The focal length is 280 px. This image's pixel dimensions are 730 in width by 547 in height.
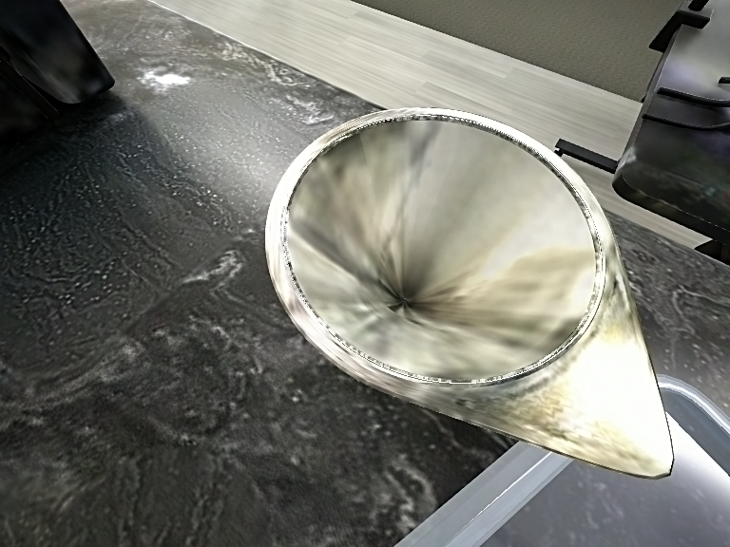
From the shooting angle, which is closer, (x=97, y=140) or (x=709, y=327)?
(x=709, y=327)

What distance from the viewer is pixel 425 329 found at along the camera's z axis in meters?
0.113

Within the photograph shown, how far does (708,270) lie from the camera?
17.2 cm

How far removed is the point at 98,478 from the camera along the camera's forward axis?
0.128m

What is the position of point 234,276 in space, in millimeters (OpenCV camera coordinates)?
(-81, 2, 171)

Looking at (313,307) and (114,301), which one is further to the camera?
(114,301)

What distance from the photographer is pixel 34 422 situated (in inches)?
5.43

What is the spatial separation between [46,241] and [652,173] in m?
0.612

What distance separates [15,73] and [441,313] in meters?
0.328

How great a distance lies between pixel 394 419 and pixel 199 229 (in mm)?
170

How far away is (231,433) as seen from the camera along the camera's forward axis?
13.5cm

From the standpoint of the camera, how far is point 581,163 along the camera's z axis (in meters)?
1.389

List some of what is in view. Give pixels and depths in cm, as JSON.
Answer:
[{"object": "metal pour-over coffee dripper", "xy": [359, 229], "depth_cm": 12.4}]

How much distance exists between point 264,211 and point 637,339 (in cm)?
19.5

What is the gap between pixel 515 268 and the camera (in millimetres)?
107

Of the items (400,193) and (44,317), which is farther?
(44,317)

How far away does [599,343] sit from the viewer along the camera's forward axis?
72mm

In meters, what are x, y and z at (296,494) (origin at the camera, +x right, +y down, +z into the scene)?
(-0.031, 0.100, 0.125)
